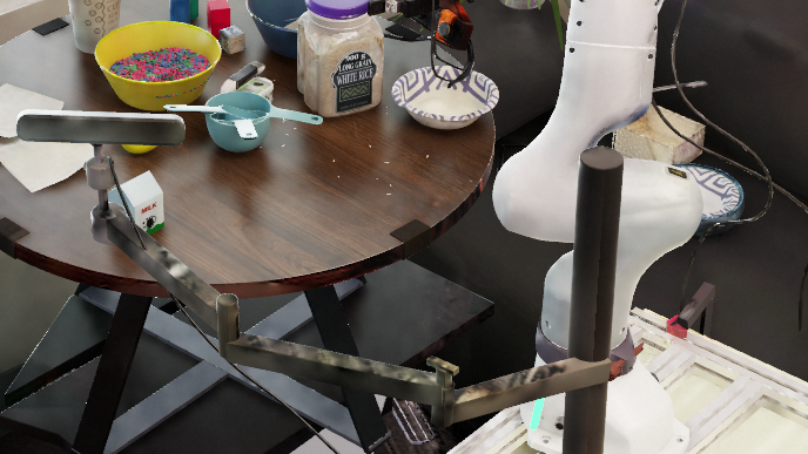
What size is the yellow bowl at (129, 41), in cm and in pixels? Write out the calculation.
Actual size ≈ 16.8 cm
Edges: (100, 66), (214, 66)
Size in pixels = 214 − 100 = 114 px
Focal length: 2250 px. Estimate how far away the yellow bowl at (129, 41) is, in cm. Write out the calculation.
Distance from the camera = focal length × actual size ÷ size in pixels = 2250 × 16.8 ÷ 114 = 331.6 cm
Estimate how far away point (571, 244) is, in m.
4.096
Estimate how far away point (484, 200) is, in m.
4.205
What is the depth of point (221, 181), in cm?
300.5
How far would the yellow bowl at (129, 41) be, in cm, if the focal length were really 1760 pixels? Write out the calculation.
Distance from the camera = focal length × actual size ÷ size in pixels = 1760 × 16.8 ÷ 114 = 259.4 cm
